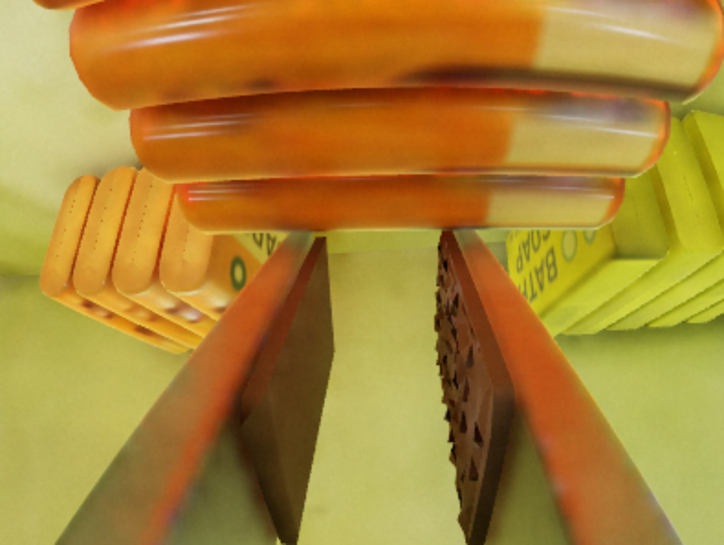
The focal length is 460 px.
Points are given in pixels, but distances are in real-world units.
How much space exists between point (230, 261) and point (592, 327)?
4.31 inches

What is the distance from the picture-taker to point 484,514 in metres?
0.04

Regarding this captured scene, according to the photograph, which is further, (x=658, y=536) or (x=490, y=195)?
(x=490, y=195)

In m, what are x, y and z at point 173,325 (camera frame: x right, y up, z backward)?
(-0.059, -0.017, -0.137)

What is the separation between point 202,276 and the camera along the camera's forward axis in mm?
99

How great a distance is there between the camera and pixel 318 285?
0.07 m

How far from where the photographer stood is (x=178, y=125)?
0.05 m

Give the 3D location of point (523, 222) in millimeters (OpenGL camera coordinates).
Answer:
(25, 7, -67)

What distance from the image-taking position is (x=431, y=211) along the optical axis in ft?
0.21

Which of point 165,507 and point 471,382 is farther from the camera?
point 471,382

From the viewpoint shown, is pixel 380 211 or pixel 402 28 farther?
pixel 380 211

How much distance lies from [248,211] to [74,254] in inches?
3.09

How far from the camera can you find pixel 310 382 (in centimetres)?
6.5

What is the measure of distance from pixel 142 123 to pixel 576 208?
61mm

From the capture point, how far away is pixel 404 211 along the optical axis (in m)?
0.07

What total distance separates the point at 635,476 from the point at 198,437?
33 millimetres

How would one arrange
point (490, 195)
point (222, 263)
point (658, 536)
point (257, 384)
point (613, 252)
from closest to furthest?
point (658, 536), point (257, 384), point (490, 195), point (613, 252), point (222, 263)

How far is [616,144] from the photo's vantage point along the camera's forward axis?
48 millimetres

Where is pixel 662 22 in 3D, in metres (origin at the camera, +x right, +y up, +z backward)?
(0.028, 0.023, -0.032)

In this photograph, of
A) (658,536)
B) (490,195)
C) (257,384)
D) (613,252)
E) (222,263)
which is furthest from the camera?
(222,263)

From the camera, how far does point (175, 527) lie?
0.03 metres

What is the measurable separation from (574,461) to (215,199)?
0.188ft

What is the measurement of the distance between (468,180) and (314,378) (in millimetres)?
36
